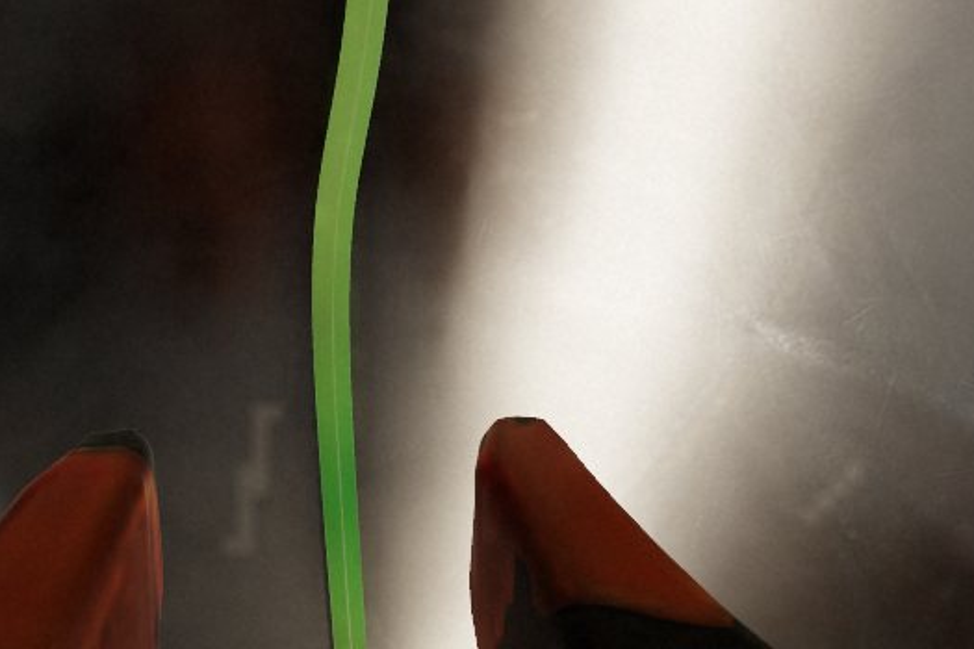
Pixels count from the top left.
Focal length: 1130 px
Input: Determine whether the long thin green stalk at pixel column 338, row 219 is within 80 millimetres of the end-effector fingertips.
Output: yes
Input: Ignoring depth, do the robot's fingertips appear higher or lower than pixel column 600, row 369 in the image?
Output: lower
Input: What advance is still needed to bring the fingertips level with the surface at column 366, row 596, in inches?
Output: 1.3 inches
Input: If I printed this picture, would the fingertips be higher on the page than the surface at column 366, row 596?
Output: yes
